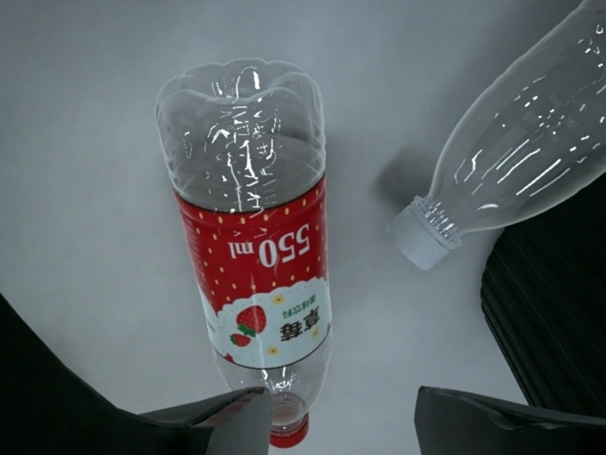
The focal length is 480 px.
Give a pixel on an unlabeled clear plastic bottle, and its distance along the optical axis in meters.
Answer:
[584, 119], 0.182 meters

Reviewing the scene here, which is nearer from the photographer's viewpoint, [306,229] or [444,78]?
[306,229]

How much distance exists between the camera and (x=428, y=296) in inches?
12.17

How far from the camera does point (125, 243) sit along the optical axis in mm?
250

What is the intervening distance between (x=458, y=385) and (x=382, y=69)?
26.4 centimetres

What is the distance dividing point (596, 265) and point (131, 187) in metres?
0.221

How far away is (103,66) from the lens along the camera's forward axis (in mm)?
199

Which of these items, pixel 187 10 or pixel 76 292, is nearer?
pixel 187 10

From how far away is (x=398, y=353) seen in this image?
1.109 feet

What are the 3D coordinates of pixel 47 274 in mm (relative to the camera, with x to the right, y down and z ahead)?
(-134, 25, 254)

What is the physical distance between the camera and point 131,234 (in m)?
0.247

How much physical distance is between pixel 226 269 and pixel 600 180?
19.4 cm

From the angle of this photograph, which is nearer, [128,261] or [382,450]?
[128,261]

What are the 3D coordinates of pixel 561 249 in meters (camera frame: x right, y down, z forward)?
(0.129, 0.011, 0.239)

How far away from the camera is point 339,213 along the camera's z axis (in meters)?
0.261

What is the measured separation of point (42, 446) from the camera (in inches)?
1.04

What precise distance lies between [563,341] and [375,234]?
4.22 inches

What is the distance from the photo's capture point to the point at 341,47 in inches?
8.26
